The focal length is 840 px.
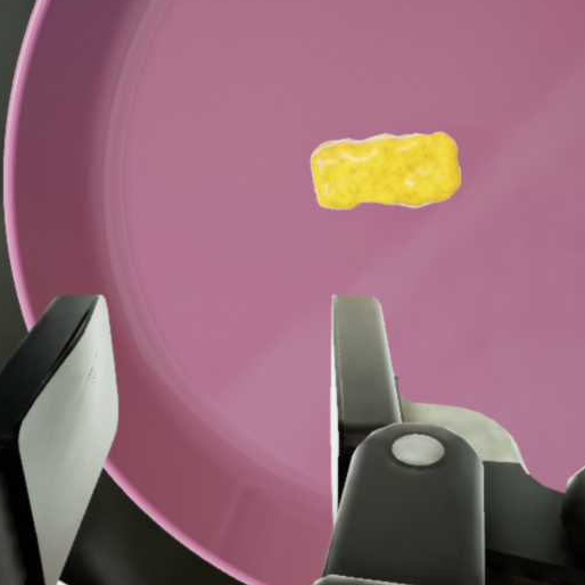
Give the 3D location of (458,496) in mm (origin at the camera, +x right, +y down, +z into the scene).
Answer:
(14, 17, 70)

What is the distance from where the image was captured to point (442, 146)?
156mm

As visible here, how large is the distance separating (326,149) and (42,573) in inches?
3.72

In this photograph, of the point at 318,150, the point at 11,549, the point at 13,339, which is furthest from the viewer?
the point at 13,339

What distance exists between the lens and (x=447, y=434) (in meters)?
0.079

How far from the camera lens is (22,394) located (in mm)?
92

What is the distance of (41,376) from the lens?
9.6 cm

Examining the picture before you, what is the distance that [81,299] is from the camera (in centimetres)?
11.6

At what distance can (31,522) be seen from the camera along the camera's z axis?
0.089 meters

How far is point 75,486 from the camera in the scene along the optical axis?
10.4cm

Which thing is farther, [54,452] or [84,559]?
[84,559]

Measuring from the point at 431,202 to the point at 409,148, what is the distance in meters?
0.012

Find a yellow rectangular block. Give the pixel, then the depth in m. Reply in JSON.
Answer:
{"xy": [385, 156], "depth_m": 0.156}

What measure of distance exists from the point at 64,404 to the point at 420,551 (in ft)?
0.167

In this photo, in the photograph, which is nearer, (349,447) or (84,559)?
(349,447)

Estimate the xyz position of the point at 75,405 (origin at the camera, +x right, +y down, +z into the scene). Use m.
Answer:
(-0.026, 0.014, 0.103)

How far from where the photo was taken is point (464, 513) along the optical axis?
0.068 metres

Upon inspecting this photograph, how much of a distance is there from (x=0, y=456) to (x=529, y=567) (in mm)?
52
